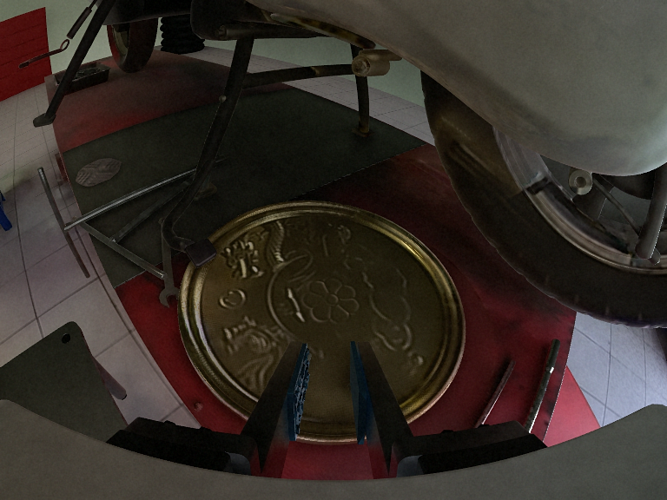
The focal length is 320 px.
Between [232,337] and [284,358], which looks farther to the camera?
[232,337]

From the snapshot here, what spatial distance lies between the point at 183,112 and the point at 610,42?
0.691m

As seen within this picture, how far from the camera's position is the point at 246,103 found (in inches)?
25.03

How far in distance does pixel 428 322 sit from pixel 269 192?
25.0cm

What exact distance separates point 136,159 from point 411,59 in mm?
452

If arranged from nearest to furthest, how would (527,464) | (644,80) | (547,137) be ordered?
(527,464), (644,80), (547,137)

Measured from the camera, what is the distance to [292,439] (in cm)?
8.7

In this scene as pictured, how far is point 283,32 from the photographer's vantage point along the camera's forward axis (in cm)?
31.7

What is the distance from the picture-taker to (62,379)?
20.4 centimetres

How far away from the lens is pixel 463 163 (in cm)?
26.4

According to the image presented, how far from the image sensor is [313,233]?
0.345 meters

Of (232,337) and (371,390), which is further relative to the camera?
(232,337)

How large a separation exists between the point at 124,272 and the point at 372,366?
0.274 metres

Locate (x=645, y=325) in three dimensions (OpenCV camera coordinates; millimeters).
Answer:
(296, 72, 187)

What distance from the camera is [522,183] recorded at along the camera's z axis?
0.248m

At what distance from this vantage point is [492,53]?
0.329 ft

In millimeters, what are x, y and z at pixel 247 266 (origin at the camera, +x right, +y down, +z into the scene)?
(-82, 16, 295)

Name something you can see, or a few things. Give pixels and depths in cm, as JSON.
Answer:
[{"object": "metal wrench", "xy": [168, 266], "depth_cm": 27.7}]
